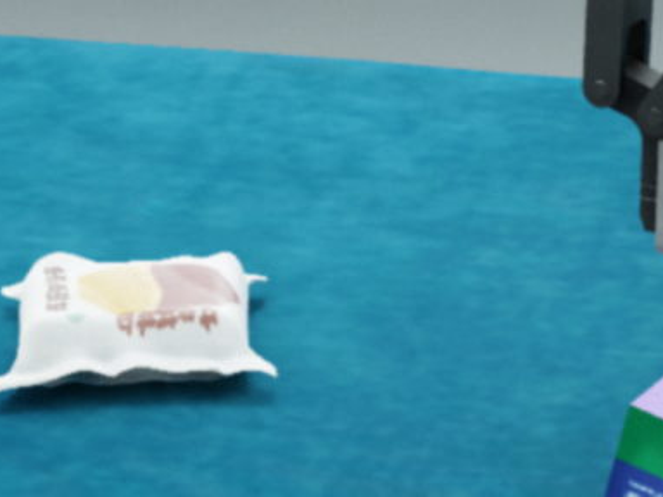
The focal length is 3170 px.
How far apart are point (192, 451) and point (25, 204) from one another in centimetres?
25.1

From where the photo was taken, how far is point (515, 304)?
112.2 cm

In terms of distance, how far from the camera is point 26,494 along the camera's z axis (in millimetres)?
966

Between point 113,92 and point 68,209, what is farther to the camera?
point 113,92

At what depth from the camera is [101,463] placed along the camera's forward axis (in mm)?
988

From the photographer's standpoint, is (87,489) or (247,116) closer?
(87,489)

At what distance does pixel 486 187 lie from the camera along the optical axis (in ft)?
4.09

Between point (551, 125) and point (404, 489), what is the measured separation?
380mm

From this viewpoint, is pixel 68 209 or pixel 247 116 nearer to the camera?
pixel 68 209

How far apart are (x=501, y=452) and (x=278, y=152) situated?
0.32 meters

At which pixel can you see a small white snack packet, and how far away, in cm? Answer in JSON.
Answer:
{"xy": [133, 301], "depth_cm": 105.5}

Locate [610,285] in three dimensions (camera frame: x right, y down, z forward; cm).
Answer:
(10.0, 1.3, 114.1)

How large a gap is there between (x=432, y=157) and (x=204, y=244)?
0.14 meters

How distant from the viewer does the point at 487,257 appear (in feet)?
3.83

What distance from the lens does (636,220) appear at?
1.21 metres

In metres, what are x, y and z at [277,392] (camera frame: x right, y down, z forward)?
(-0.018, 0.048, 1.044)

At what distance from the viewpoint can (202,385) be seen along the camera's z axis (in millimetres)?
1049

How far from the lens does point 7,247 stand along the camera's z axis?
1.18 m
